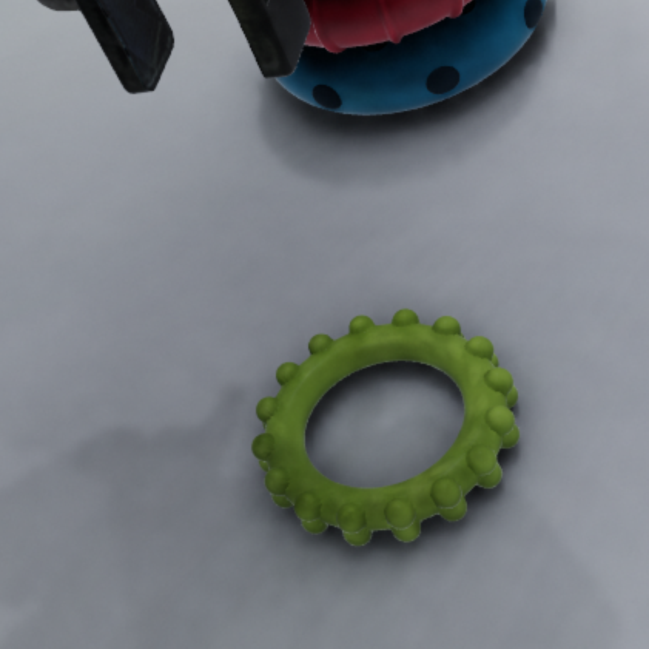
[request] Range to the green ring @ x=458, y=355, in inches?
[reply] 14.8
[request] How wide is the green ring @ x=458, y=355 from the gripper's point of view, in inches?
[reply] 2.6
